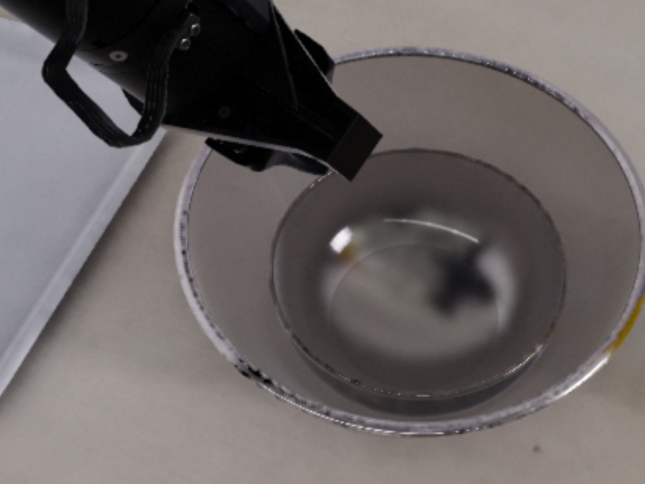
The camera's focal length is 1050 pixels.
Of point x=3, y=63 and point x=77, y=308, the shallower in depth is point x=77, y=308.
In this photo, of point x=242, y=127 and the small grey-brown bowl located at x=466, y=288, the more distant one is the small grey-brown bowl located at x=466, y=288.
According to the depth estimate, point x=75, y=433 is 51 centimetres from the camera.
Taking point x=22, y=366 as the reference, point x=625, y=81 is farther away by 9 centimetres.
